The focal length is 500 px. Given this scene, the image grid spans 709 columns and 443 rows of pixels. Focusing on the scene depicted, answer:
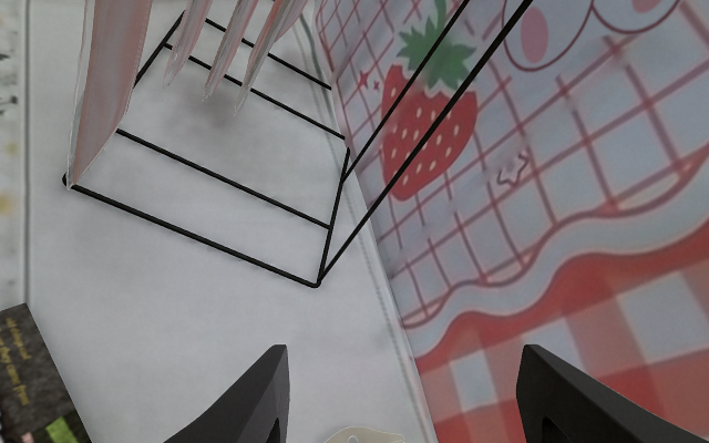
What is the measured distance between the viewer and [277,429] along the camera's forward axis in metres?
0.095

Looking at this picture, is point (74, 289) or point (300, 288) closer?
point (74, 289)

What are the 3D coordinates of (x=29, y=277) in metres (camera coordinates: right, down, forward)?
(-0.212, 0.036, 0.325)

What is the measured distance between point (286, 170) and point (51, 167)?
0.640 ft

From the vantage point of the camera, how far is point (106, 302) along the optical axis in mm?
341

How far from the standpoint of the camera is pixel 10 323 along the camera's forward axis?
29.6 centimetres

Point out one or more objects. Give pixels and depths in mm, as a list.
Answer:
- black wire display rack (133, 210): 379 mm
- flat rectangular packet (109, 62): 275 mm

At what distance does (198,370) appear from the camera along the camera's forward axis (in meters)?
0.347

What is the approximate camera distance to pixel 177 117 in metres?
0.451

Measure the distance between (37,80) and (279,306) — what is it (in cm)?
26.7

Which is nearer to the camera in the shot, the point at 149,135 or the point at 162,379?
the point at 162,379

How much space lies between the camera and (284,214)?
0.454 metres

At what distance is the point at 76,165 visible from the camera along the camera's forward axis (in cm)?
31.5

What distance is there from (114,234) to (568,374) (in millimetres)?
354

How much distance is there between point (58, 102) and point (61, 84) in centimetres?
2.0

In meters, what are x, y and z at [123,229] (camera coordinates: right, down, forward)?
(-0.173, 0.006, 0.373)

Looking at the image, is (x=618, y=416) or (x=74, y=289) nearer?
(x=618, y=416)

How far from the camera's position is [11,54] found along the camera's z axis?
1.319 ft
